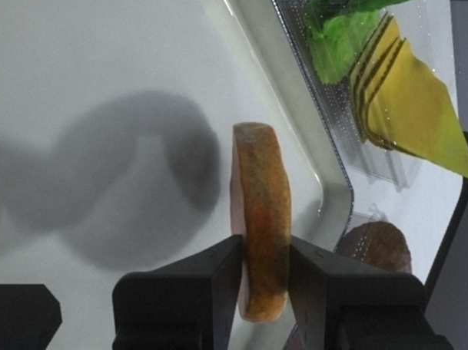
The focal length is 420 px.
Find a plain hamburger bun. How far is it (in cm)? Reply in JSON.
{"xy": [257, 222], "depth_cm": 16.5}
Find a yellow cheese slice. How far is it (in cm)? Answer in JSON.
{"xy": [434, 137], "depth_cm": 34.5}
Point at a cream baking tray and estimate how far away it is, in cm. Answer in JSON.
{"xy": [242, 5], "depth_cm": 24.4}
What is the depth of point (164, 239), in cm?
24.1
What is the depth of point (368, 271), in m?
0.12
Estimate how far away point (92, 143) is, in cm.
19.4
